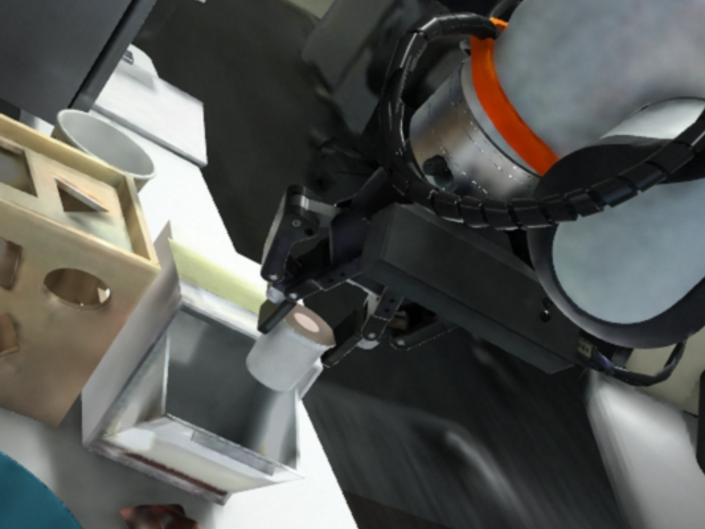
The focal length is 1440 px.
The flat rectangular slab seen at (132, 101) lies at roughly 165.4 cm from the camera.
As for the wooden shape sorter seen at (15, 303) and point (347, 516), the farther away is point (347, 516).
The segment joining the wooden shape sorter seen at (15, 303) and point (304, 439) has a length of 34.6 cm.
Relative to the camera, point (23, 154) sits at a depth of 101.2 cm.
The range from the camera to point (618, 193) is 59.7 cm.
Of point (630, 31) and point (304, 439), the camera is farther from point (304, 439).
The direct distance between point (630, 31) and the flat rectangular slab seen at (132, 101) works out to 103.8 cm.
